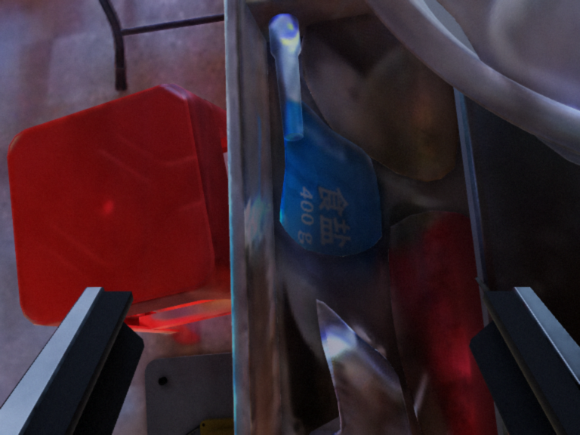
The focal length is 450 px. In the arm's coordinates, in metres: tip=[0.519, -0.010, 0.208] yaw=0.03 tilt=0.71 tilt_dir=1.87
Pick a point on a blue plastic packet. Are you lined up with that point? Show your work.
Blue plastic packet: at (316, 215)
Going straight down, the gripper lands at: (363, 282)
Error right in the image ≈ -0.033 m
Error up in the image ≈ 0.054 m
Image right, in the arm's axes = (cos(yaw), sin(yaw)) = (cos(0.03), sin(0.03)) = (1.000, 0.030)
Image up, in the arm's axes = (-sin(yaw), cos(yaw)) = (-0.030, 1.000)
Move = error right × image right + error up × image up = -0.033 × (1.000, 0.030) + 0.054 × (-0.030, 1.000) = (-0.035, 0.053) m
Goal = tip + move = (0.519, -0.010) + (-0.035, 0.053) = (0.484, 0.043) m
Length of the move = √((-0.035)² + 0.053²) = 0.064 m
Lined up (within 0.02 m)? 0.064 ≥ 0.02, so no
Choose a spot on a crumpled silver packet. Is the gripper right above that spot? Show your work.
Crumpled silver packet: at (377, 405)
Going straight down, the gripper lands at: (363, 282)
Error right in the image ≈ 0.011 m
Error up in the image ≈ -0.089 m
Image right, in the arm's axes = (cos(yaw), sin(yaw)) = (cos(0.03), sin(0.03)) = (1.000, 0.030)
Image up, in the arm's axes = (-sin(yaw), cos(yaw)) = (-0.030, 1.000)
Move = error right × image right + error up × image up = 0.011 × (1.000, 0.030) + (-0.089) × (-0.030, 1.000) = (0.014, -0.089) m
Goal = tip + move = (0.519, -0.010) + (0.014, -0.089) = (0.533, -0.099) m
Length of the move = √(0.014² + (-0.089)²) = 0.090 m
Lined up (within 0.02 m)? 0.090 ≥ 0.02, so no
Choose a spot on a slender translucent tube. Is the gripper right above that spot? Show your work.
Slender translucent tube: at (289, 100)
Going straight down, the gripper lands at: (363, 282)
Error right in the image ≈ -0.050 m
Error up in the image ≈ 0.144 m
Image right, in the arm's axes = (cos(yaw), sin(yaw)) = (cos(0.03), sin(0.03)) = (1.000, 0.030)
Image up, in the arm's axes = (-sin(yaw), cos(yaw)) = (-0.030, 1.000)
Move = error right × image right + error up × image up = -0.050 × (1.000, 0.030) + 0.144 × (-0.030, 1.000) = (-0.054, 0.142) m
Goal = tip + move = (0.519, -0.010) + (-0.054, 0.142) = (0.465, 0.132) m
Length of the move = √((-0.054)² + 0.142²) = 0.152 m
Lined up (within 0.02 m)? 0.152 ≥ 0.02, so no
